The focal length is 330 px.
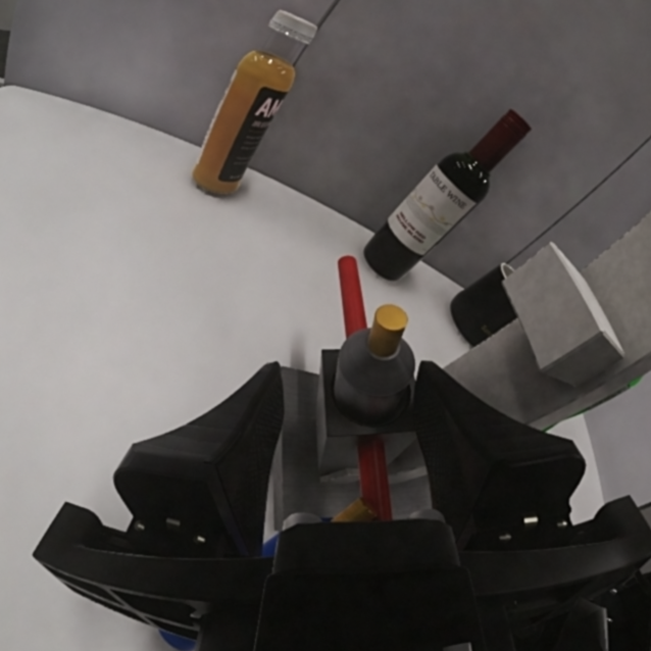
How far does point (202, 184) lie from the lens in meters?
0.296

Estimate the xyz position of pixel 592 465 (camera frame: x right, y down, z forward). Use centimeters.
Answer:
(54.4, 28.6, 48.2)

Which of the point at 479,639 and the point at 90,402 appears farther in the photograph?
the point at 90,402

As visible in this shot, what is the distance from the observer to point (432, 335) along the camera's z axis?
37.9 cm

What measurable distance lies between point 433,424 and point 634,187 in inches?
21.14

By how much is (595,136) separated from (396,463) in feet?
1.490

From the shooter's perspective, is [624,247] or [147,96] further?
[147,96]

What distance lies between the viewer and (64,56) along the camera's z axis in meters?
0.219

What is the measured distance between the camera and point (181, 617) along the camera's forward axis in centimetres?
4.4

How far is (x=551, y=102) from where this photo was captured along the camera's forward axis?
0.860ft

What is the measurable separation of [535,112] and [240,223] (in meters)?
0.361

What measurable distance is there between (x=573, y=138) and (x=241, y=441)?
0.475 m

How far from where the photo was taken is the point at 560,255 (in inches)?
3.67

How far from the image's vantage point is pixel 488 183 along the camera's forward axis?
28.6 cm

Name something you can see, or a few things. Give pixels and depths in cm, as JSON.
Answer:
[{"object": "grey cylinder", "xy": [371, 379], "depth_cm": 10.7}, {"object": "orange juice bottle", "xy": [268, 81], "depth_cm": 22.0}, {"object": "dark wine bottle", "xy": [398, 256], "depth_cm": 35.6}]

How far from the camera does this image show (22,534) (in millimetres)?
95

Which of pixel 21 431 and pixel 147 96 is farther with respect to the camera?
pixel 147 96

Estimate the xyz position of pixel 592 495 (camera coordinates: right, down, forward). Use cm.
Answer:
(50.1, 31.9, 42.5)
